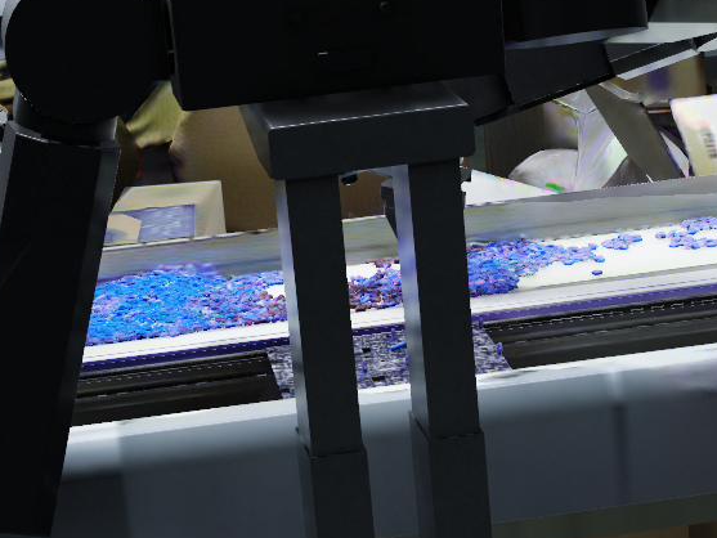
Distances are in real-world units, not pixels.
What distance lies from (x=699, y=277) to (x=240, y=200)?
131.2cm

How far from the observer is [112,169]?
1789 mm

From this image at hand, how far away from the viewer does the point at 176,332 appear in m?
2.263

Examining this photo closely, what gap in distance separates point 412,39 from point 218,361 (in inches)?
21.84

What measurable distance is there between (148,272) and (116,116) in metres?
0.676

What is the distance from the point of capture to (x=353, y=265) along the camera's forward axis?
8.075 ft

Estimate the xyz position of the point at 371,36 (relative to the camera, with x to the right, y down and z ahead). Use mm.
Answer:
(10, -182, 1765)

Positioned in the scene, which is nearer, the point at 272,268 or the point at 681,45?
the point at 681,45

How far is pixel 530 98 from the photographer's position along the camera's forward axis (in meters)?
2.192

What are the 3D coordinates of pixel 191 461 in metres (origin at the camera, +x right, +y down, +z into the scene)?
(-0.148, 0.170, 1.995)

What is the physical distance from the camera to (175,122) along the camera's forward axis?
3.574 meters

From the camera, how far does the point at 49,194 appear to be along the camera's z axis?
1763 millimetres

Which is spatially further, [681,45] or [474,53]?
[681,45]

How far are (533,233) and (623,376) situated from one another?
1.509ft

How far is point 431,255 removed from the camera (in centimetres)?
172.8

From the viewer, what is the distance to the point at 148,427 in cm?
200.7
